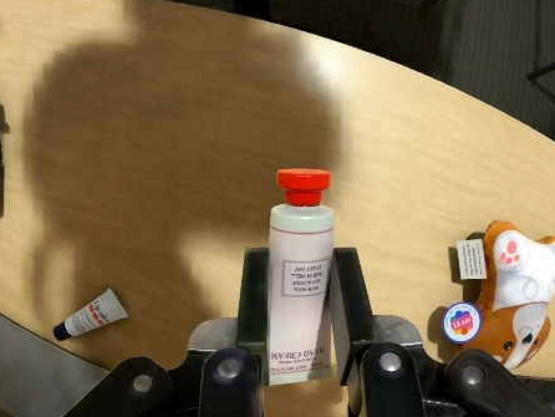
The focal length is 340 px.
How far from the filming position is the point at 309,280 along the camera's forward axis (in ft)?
0.332

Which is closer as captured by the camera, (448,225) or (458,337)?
(458,337)

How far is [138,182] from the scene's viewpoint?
0.854 ft

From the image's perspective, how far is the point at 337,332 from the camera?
9.0 cm

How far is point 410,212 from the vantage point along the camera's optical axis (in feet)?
0.846

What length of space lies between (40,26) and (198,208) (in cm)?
26.2

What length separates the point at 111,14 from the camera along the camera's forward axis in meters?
0.252

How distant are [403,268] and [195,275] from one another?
0.555 ft

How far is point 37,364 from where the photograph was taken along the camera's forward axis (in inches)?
10.50

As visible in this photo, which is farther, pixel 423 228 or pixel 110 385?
pixel 423 228

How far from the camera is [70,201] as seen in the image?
26.3 centimetres

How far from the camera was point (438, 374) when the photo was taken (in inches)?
2.56

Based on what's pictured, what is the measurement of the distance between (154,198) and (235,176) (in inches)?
2.72

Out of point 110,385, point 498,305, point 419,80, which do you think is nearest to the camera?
point 110,385

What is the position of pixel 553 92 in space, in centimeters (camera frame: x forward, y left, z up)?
(97.6, -110.3, 45.6)

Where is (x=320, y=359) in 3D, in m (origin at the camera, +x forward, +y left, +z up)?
(0.117, -0.016, -0.056)

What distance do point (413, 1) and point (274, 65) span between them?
1062 mm
